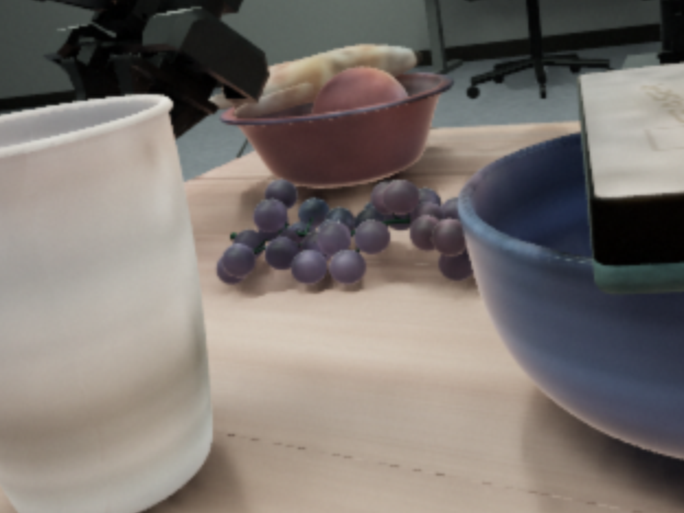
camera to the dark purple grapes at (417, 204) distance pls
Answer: Estimated at 357 millimeters.
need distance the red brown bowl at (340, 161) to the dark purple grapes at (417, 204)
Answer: Roughly 160 millimeters.
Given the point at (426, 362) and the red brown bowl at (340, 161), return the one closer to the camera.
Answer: Closer: the point at (426, 362)
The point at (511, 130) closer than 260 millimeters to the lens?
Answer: No
